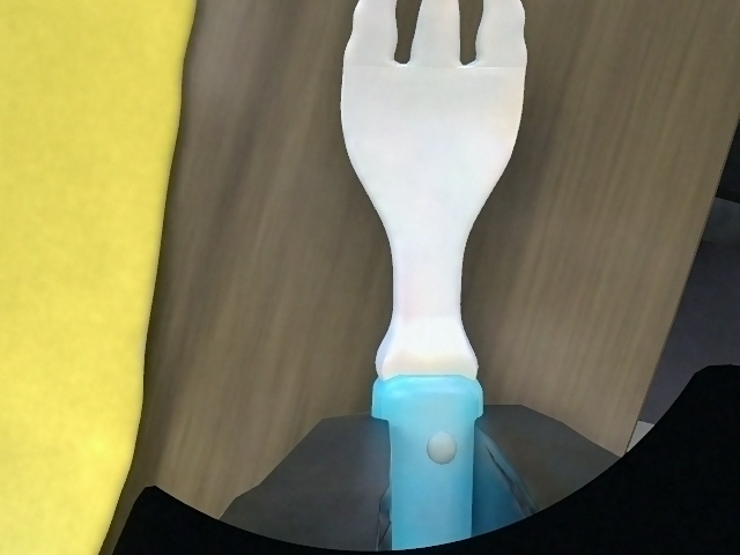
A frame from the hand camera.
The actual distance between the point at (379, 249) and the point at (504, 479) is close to four centimetres.
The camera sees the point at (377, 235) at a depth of eight centimetres.
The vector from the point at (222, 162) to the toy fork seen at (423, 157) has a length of three centimetres.
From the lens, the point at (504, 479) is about six centimetres away.
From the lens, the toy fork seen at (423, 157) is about seven centimetres away.
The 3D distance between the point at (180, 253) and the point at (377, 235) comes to three centimetres.
